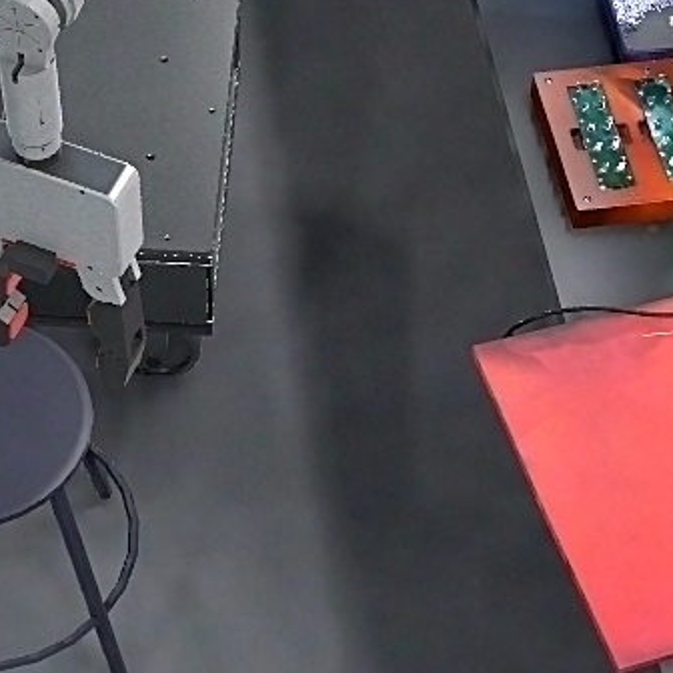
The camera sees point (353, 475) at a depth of 2.99 metres.
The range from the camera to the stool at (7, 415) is 2.47 metres.
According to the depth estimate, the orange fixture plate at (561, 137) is 2.33 metres from the camera.
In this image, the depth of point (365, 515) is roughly 2.94 metres.
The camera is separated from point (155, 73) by 2.89 metres.
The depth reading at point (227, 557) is 2.89 metres.
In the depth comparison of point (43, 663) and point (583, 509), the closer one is point (583, 509).
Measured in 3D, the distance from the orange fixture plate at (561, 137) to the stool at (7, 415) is 0.75 metres.
